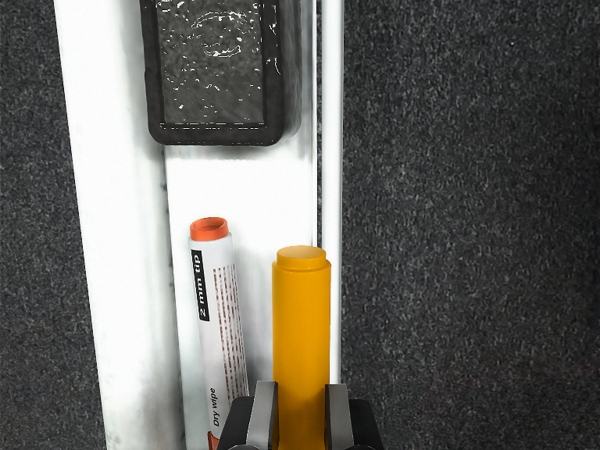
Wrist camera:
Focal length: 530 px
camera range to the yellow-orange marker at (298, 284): 16.7 cm.
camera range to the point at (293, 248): 17.8 cm.
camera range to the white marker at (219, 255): 20.8 cm.
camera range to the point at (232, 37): 17.2 cm.
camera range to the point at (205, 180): 21.8 cm.
